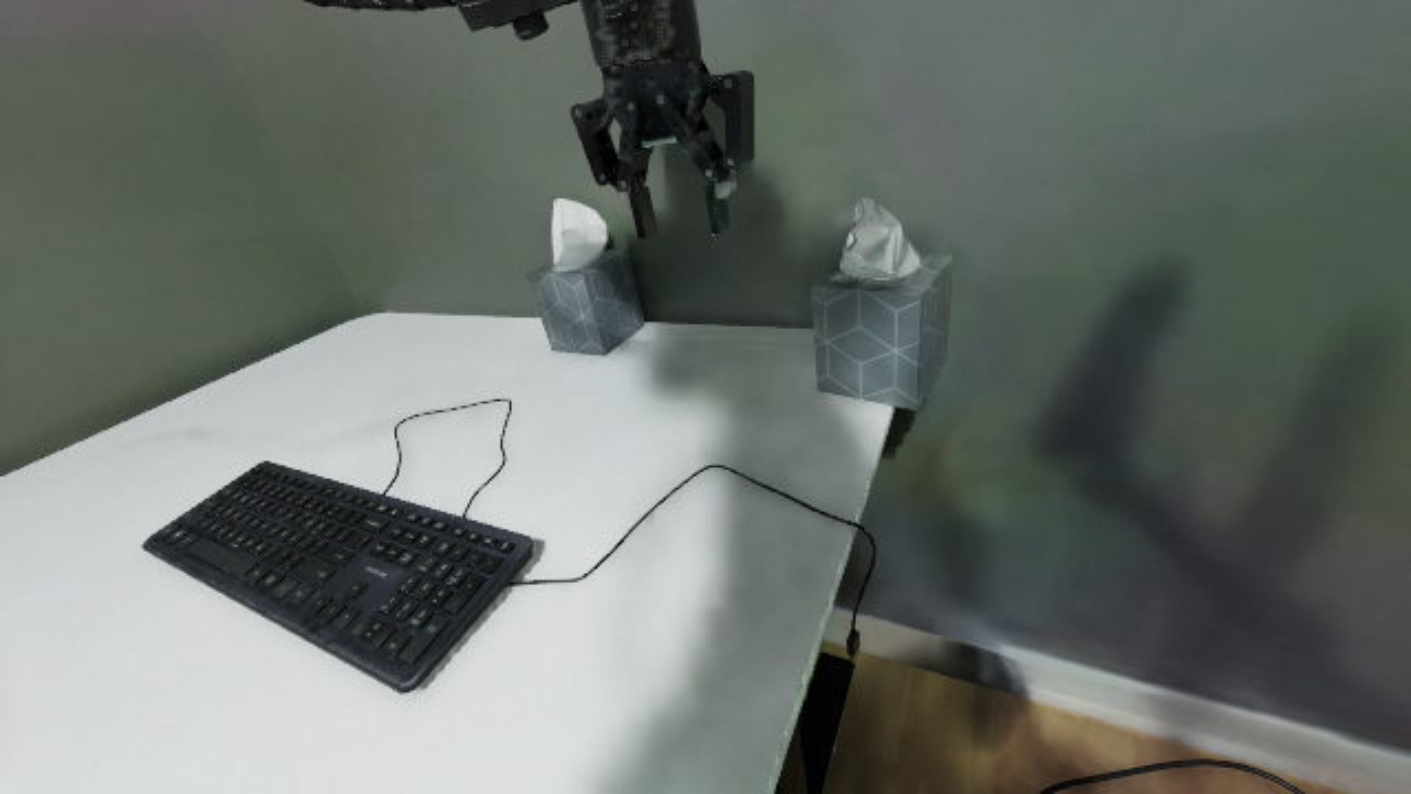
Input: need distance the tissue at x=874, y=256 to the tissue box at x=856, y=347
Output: About 9.8 centimetres, straight-line.
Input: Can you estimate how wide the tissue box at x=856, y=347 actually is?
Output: I'd estimate 14.9 centimetres.
